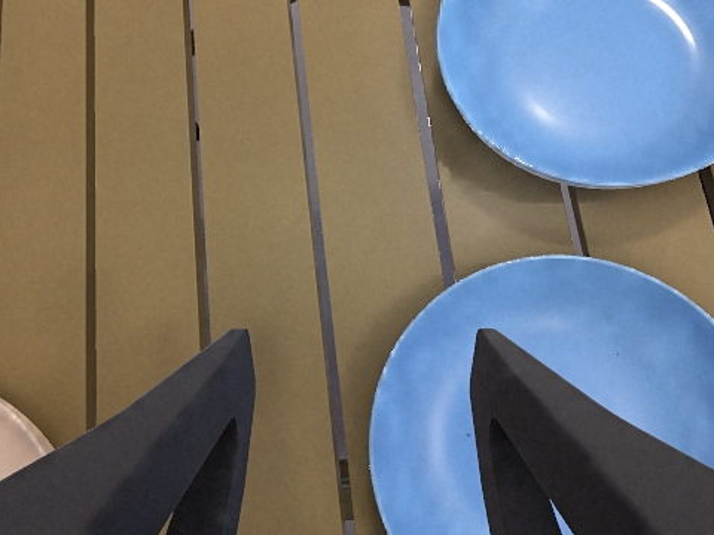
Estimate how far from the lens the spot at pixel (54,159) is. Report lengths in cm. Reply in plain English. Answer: Measured from the camera, the spot at pixel (54,159) is 28.0 centimeters away.
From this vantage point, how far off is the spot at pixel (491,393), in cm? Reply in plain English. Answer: The range from the camera to the spot at pixel (491,393) is 8.2 centimeters.
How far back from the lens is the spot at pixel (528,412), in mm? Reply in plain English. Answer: From the lens, the spot at pixel (528,412) is about 66 millimeters away.
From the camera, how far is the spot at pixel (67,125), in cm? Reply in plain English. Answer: The spot at pixel (67,125) appears at a camera distance of 28.3 centimeters.
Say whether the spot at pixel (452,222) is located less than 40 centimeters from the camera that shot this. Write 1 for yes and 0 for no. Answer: 1
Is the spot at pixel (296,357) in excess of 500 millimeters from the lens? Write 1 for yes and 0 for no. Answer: 0
